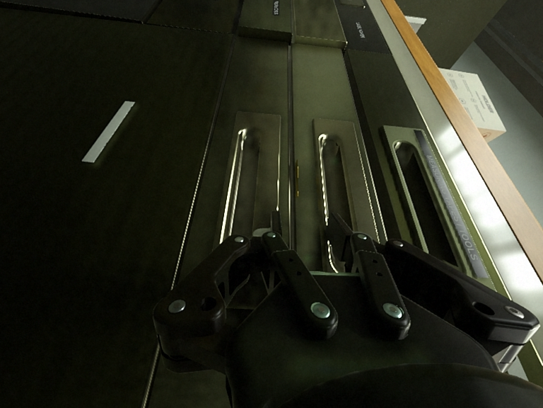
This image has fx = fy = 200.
Need to know the nearer one: the point at x=162, y=186 or the point at x=20, y=37.
the point at x=162, y=186
Tell me: the point at x=294, y=166 or the point at x=241, y=341, which is nearer the camera?
the point at x=241, y=341
Range to the point at x=252, y=150 (inches)?
8.8 inches
I'd like the distance from the camera to the point at x=88, y=131. Measure in inches.
7.9 inches
i need the depth for the point at x=510, y=246
Measure in inches.
7.3 inches
Can you measure the point at x=294, y=166 to the point at x=510, y=246 (inches)?
8.5 inches
